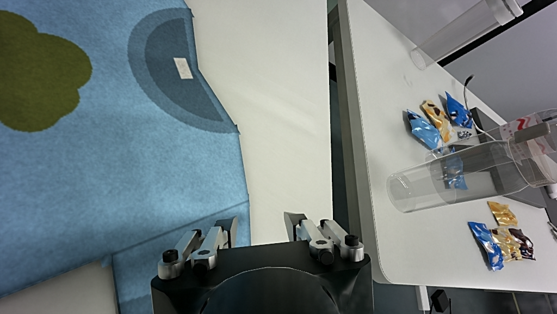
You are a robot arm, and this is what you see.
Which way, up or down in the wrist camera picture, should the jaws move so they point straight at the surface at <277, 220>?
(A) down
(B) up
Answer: A
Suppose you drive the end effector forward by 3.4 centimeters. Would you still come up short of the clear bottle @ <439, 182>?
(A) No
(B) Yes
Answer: B
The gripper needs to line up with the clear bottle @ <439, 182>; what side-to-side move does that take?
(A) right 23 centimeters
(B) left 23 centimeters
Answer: A
